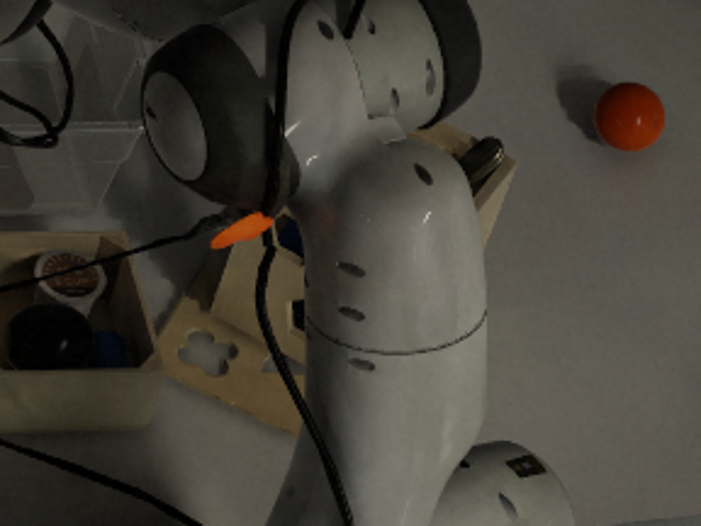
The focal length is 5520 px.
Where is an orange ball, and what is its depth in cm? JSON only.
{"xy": [629, 113], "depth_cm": 405.6}
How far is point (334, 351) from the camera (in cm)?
331.6
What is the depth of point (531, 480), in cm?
344.5
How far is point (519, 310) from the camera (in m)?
3.96
